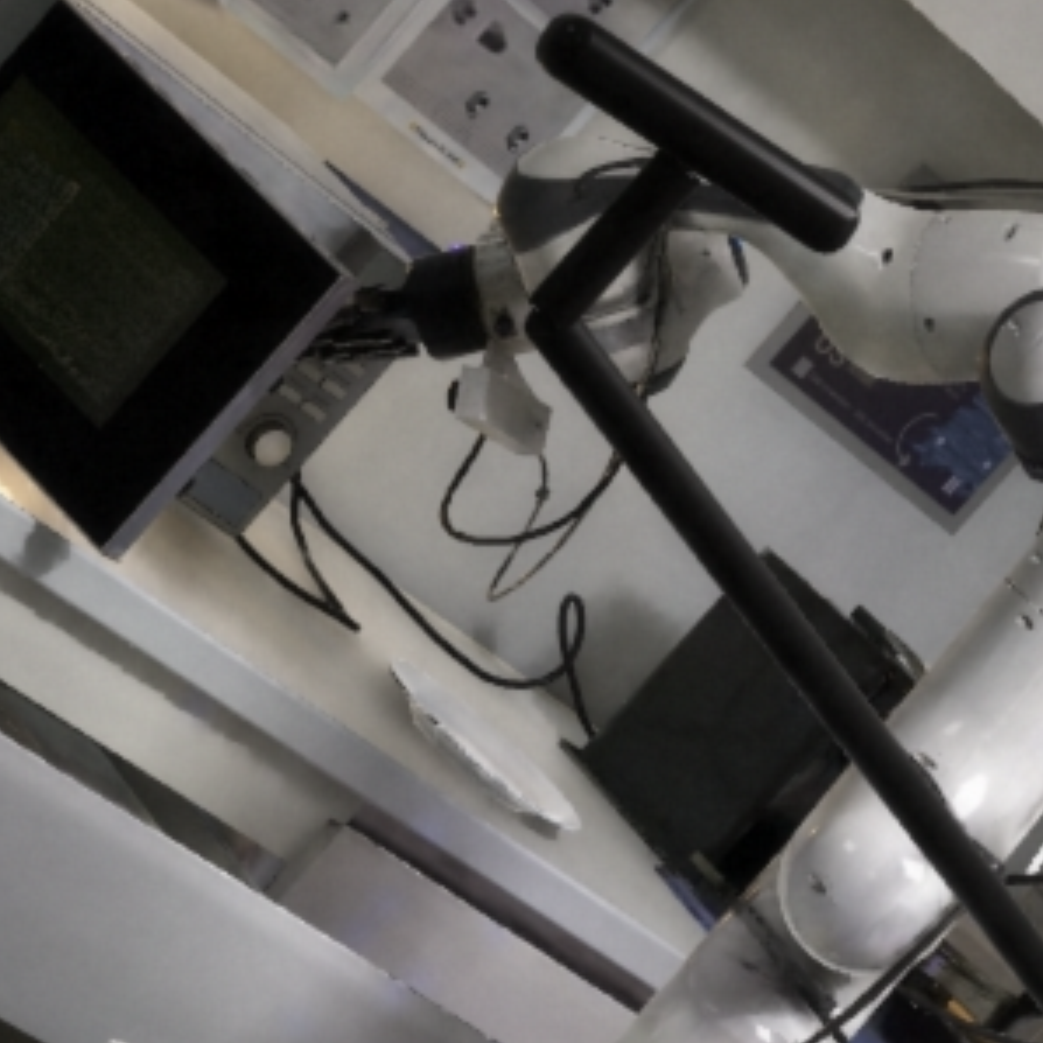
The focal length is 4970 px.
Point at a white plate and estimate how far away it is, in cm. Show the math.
Pixel: (491, 754)
Endpoints: (388, 669), (566, 828)
Size in the image = √((566 - 388)² + (828 - 669)²) = 239 px
Actual size ≈ 17.5 cm
Depth = focal length · actual size / size in the image = 4970 · 17.5 / 239 = 363.9 cm
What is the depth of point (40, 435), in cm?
323.5
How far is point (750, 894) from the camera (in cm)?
310.6
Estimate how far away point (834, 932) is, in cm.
295.2
